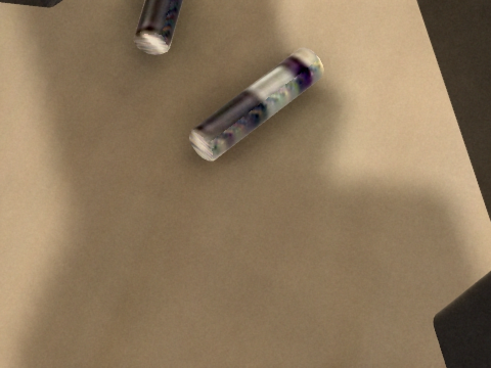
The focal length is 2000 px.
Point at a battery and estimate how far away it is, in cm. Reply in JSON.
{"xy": [297, 70], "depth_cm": 55.2}
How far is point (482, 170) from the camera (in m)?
0.327
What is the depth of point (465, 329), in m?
0.288
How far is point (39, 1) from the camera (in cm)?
44.0
